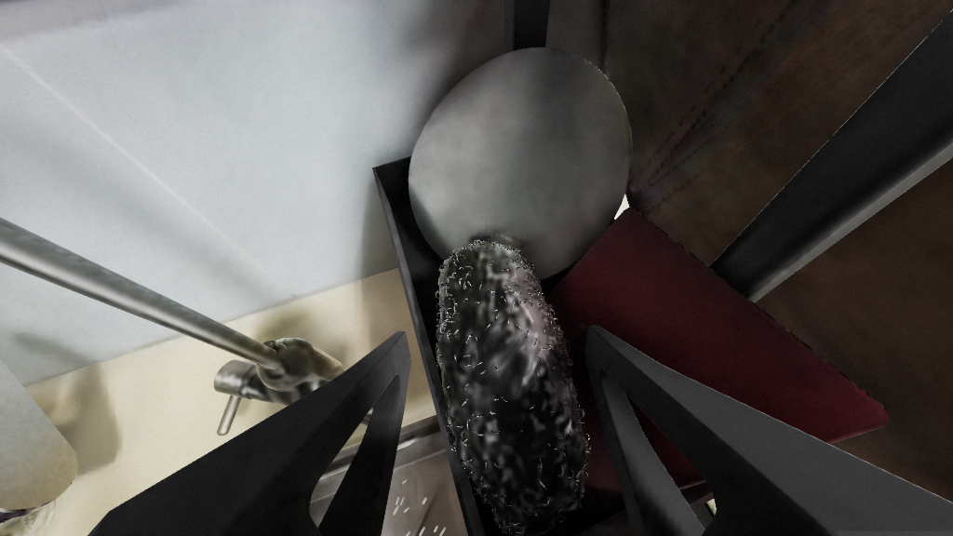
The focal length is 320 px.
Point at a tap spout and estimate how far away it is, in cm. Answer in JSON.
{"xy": [74, 271], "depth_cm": 8.6}
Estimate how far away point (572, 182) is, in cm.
14.3
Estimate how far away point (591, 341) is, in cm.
10.7
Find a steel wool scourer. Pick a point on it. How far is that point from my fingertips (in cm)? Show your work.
Where the fingertips would meet: at (496, 342), depth ~ 11.4 cm
Steel wool scourer: at (541, 433), depth ~ 10.2 cm
Ahead = object depth - fingertip depth = 10.2 - 11.4 = -1.2 cm
Right of the fingertips ~ 1.4 cm
Down from the fingertips ~ 2.7 cm
Straight-line distance = sqrt(ahead**2 + right**2 + down**2) = sqrt((-1.2)**2 + 1.4**2 + 2.7**2) = 3.3 cm
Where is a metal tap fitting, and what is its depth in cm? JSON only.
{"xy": [232, 371], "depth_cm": 18.0}
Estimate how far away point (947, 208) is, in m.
0.081
